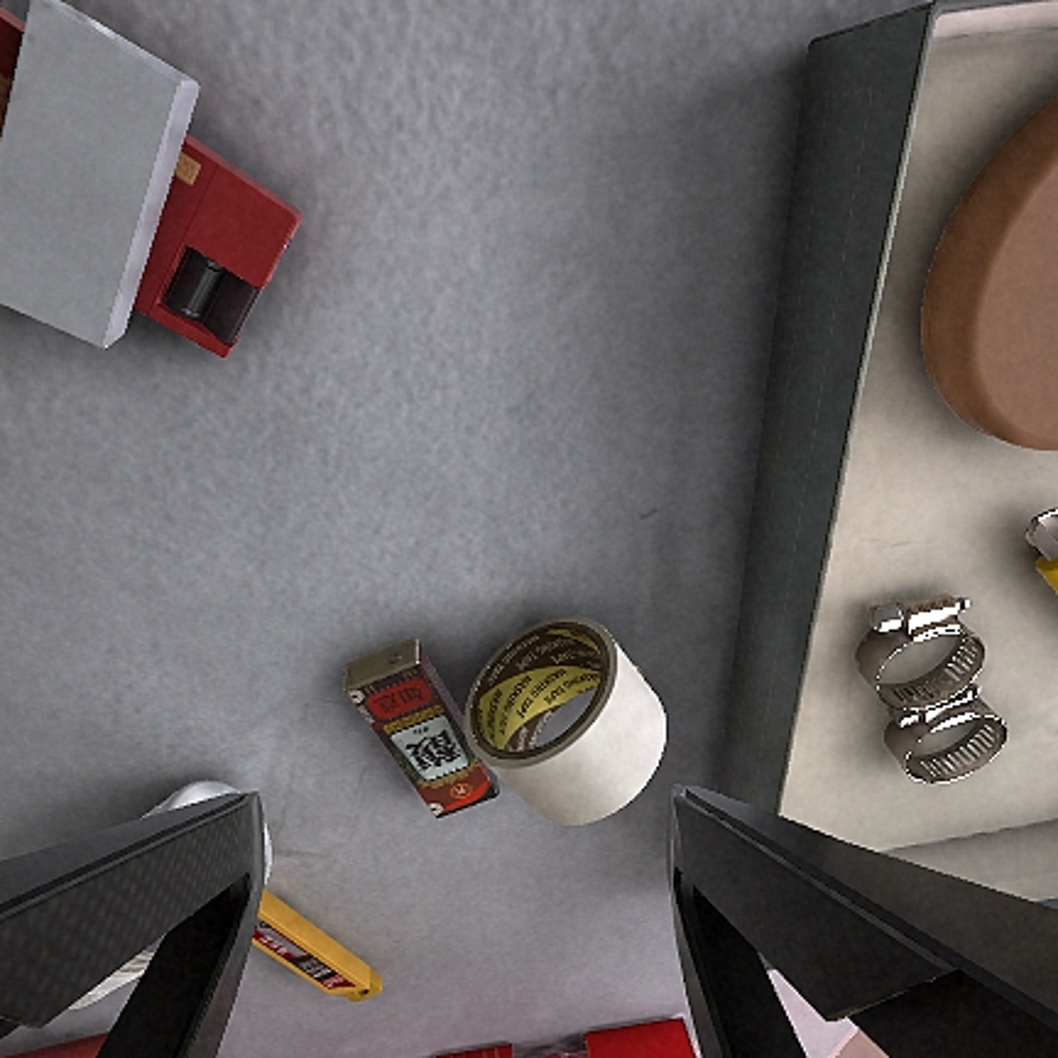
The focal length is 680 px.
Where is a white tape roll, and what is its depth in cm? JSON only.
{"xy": [608, 777], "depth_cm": 17.5}
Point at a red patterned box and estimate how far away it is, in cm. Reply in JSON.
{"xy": [405, 718], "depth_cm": 20.6}
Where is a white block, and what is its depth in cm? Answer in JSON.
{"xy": [91, 86], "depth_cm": 11.1}
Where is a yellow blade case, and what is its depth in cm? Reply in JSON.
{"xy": [302, 956], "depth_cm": 26.4}
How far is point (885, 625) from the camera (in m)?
0.21
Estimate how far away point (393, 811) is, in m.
0.24
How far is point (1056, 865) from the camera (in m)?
0.28
